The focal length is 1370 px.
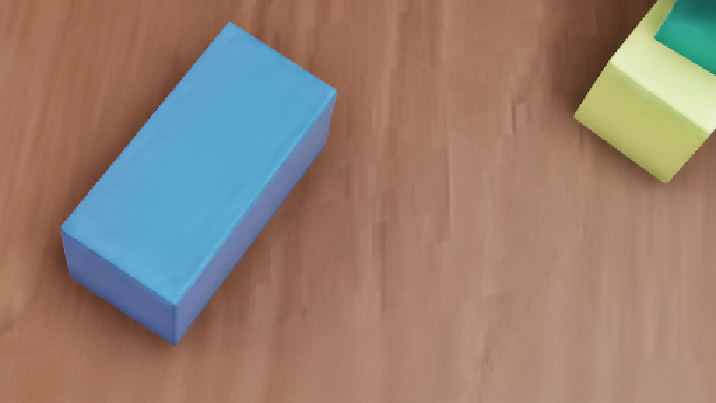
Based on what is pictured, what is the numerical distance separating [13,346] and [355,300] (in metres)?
0.075

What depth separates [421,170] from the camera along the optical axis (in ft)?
1.056

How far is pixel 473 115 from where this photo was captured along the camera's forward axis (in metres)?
0.329

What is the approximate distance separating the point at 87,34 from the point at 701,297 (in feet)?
0.514

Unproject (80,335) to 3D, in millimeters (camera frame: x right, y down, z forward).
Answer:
(-60, 29, 296)

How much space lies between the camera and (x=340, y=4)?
0.337 m

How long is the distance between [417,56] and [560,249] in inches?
2.31

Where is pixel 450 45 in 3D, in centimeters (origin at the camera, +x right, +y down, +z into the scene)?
(2.3, -3.8, 33.6)

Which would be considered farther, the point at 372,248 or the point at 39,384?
the point at 372,248

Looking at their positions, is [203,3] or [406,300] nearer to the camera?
[406,300]

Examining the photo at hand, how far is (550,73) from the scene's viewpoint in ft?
1.104

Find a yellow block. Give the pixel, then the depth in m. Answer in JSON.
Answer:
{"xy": [634, 102], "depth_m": 0.310}

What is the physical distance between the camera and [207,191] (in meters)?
0.282

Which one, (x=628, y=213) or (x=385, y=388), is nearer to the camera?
(x=385, y=388)

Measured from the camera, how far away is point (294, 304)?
12.00 inches

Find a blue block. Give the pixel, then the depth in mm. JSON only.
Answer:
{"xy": [214, 147], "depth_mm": 286}

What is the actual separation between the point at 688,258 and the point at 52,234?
0.480ft

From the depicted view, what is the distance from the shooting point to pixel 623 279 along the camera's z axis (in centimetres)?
31.7

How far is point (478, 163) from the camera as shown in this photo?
324mm
